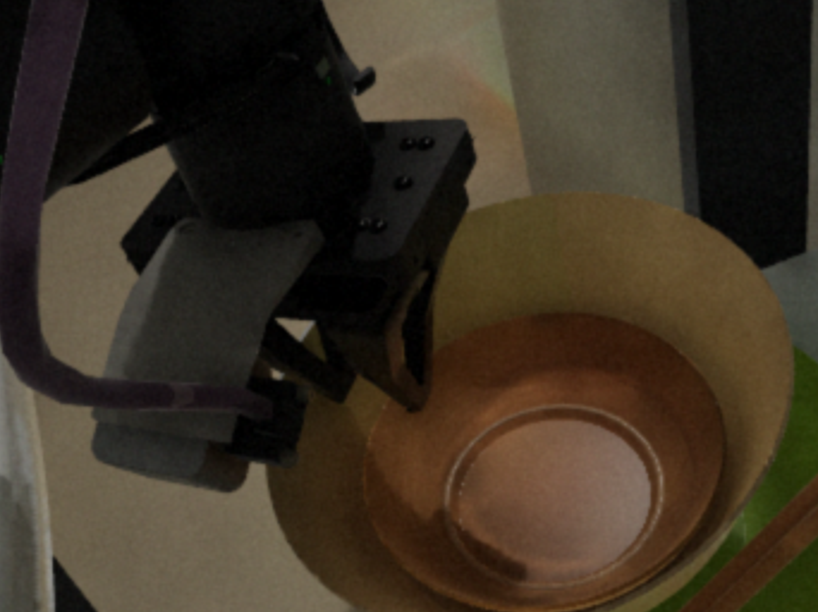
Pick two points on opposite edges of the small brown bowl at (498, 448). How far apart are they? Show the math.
Physical span ~ 12.3 cm
Edge pixels: (426, 584), (668, 342)
Span in pixels = sqrt((668 - 426)**2 + (584 - 342)**2) = 342 px
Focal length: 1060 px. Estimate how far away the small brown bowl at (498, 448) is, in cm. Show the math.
Depth = focal length * physical span / span in pixels = 1060 * 12.3 / 342 = 38.1 cm
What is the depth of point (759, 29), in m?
0.509
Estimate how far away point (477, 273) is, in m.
0.414
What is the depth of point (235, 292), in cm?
29.6
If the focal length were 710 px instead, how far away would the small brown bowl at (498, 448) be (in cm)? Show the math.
Depth = focal length * physical span / span in pixels = 710 * 12.3 / 342 = 25.5 cm
